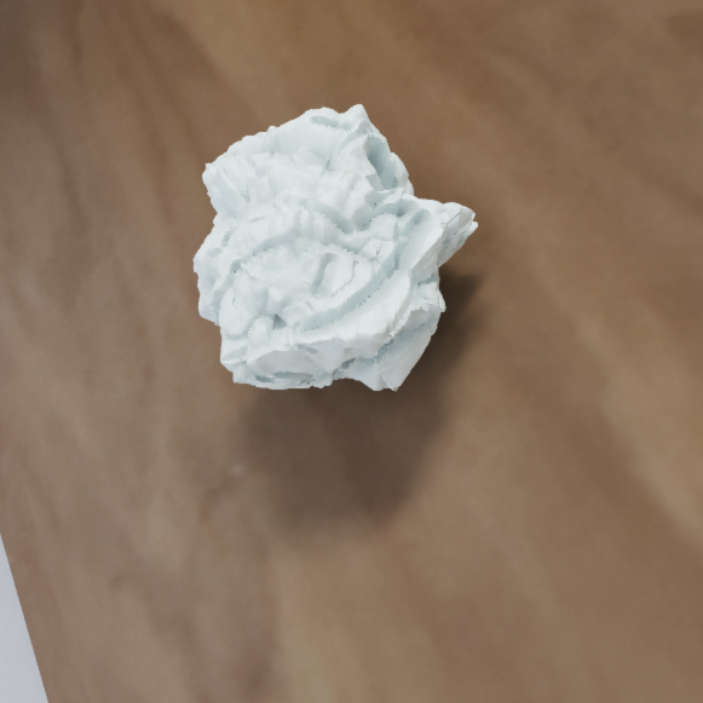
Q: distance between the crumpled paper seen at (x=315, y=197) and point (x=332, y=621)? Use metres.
Approximately 0.119 meters
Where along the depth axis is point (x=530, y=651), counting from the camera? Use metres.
Approximately 0.282 meters
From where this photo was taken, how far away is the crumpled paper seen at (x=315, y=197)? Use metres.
Approximately 0.262 meters
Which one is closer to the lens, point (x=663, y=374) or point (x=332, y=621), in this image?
Point (x=663, y=374)
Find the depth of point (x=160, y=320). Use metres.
Approximately 0.390 meters
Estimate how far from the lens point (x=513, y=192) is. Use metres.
Approximately 0.310 meters
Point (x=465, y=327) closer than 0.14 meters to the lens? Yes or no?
No
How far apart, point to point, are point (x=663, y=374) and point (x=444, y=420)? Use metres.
Approximately 0.060 meters
